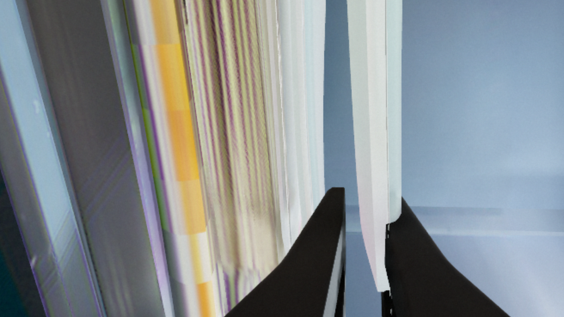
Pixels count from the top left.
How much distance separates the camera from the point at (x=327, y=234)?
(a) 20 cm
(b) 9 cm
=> b
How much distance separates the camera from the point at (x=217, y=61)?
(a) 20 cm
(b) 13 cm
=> a
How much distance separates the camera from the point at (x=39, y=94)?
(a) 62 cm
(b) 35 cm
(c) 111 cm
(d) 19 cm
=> d
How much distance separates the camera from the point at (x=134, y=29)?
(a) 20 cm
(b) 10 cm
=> a
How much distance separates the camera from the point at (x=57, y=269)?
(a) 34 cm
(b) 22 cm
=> b
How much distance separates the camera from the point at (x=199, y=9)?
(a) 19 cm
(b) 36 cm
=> a
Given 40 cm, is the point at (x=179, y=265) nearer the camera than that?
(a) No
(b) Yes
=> b
